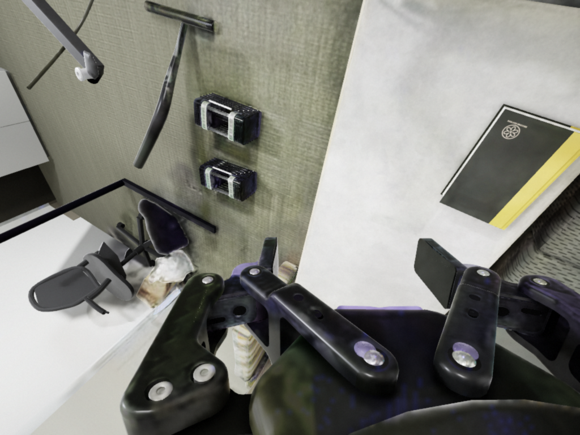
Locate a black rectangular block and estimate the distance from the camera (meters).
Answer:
(208, 174), 1.593 meters

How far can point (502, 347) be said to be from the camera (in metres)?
0.08

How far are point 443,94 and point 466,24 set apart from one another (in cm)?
13.0

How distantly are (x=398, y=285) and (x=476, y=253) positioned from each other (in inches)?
11.16

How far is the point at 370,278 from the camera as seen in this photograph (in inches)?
40.16

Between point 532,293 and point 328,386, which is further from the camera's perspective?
point 532,293

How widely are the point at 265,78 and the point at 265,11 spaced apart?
0.830 ft

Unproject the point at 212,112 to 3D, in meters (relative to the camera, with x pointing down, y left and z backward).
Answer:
(-0.537, 0.398, -1.388)

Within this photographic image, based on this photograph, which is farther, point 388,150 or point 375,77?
point 388,150

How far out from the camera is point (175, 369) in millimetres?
69

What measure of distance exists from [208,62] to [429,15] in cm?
115.9

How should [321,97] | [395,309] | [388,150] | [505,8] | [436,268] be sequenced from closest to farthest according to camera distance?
[395,309], [436,268], [505,8], [388,150], [321,97]

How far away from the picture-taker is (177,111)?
1.69 m

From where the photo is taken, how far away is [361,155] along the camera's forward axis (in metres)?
0.79

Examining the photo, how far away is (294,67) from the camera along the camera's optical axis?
1.19 meters

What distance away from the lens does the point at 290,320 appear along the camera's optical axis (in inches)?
3.34

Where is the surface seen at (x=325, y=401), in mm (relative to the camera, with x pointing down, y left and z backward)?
(43, -8, -63)

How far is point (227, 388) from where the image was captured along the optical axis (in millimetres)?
70
